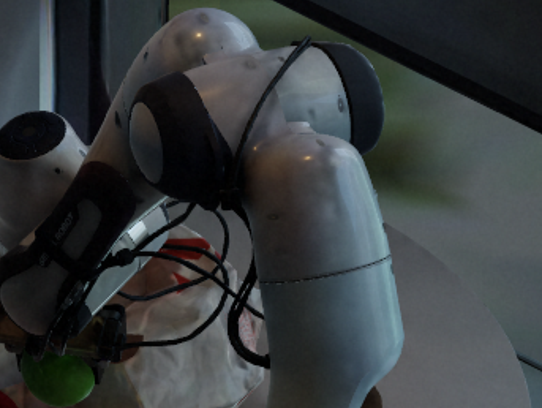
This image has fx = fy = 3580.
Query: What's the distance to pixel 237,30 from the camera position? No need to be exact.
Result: 303 centimeters
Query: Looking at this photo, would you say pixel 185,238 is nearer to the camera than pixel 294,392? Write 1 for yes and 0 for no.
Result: 0
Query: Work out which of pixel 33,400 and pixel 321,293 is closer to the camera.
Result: pixel 321,293
